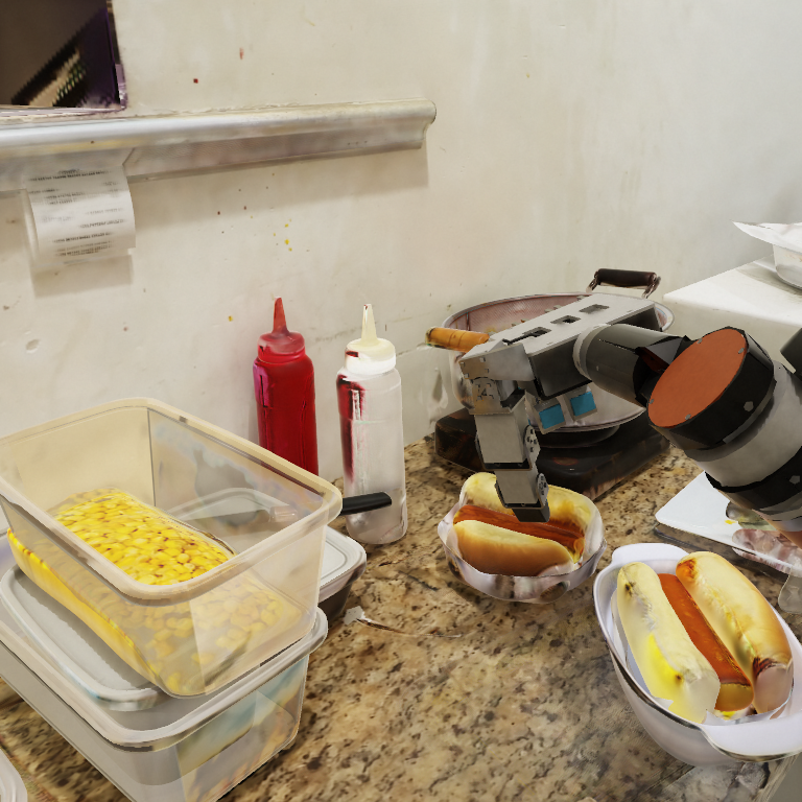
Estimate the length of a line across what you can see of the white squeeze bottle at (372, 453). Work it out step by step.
Actual span: about 6.2 cm
Endpoints: (341, 456), (403, 452)
Span in the image = sqrt((403 - 341)^2 + (456 - 452)^2) = 62 px
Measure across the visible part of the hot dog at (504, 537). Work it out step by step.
Actual span: about 15.6 cm
Endpoints: (438, 525), (600, 556)
Span in the image = sqrt((600 - 438)^2 + (556 - 525)^2) = 165 px
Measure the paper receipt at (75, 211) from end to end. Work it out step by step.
Actual span: about 8.1 cm
Endpoints: (34, 217), (132, 205)
Span in the image = sqrt((132 - 34)^2 + (217 - 205)^2) = 99 px
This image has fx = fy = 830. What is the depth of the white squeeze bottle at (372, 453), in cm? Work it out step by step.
Depth = focal length * actual span / span in the image = 830 * 6.2 / 62 = 83.0 cm
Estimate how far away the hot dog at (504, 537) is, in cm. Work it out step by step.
Depth = focal length * actual span / span in the image = 830 * 15.6 / 165 = 78.5 cm
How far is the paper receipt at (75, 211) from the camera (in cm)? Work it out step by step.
Depth = focal length * actual span / span in the image = 830 * 8.1 / 99 = 67.9 cm
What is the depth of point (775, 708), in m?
0.573
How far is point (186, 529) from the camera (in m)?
0.643
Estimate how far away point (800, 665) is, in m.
0.596
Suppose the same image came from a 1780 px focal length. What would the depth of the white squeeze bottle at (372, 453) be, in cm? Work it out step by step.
Depth = focal length * actual span / span in the image = 1780 * 6.2 / 62 = 178.0 cm
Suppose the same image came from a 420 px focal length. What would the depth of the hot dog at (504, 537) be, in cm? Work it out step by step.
Depth = focal length * actual span / span in the image = 420 * 15.6 / 165 = 39.7 cm
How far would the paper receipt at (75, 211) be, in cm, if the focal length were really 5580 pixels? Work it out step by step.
Depth = focal length * actual span / span in the image = 5580 * 8.1 / 99 = 456.5 cm
